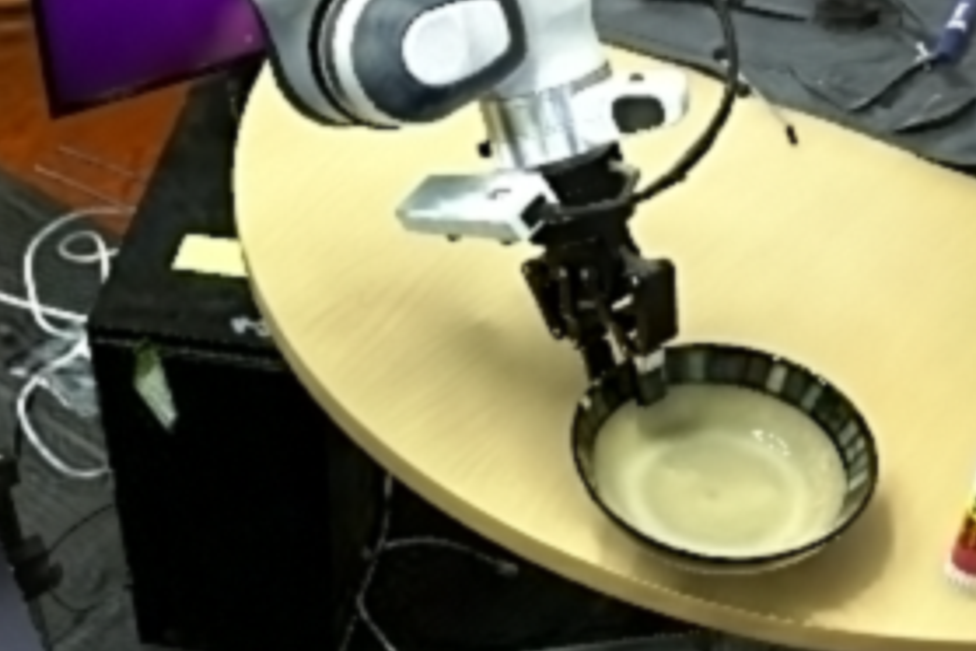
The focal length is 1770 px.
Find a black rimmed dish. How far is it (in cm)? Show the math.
Position in the image: (718, 467)
Edges: (574, 458), (877, 458)
Apparent size = 877 − 574 = 303 px
Actual size ≈ 19.5 cm
Depth = focal length × actual size ÷ apparent size = 1770 × 19.5 ÷ 303 = 113.9 cm
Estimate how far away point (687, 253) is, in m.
1.389
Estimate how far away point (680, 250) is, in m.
1.392
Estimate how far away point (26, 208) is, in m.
2.633
